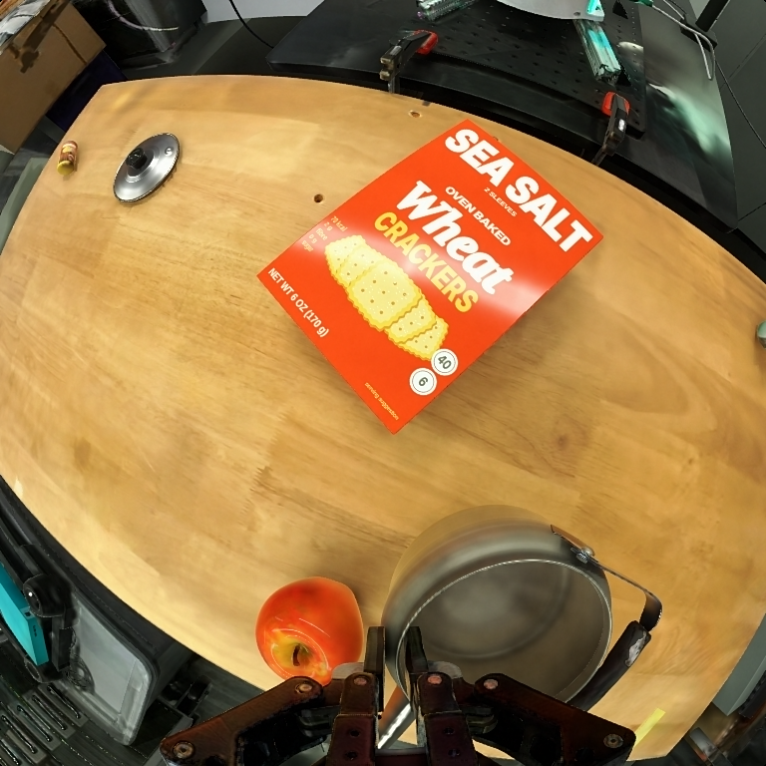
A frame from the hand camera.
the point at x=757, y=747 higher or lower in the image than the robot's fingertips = Lower
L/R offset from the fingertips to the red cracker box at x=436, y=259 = Right: 3 centimetres
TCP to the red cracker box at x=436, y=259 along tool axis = 6 centimetres
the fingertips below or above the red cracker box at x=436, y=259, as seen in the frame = Below
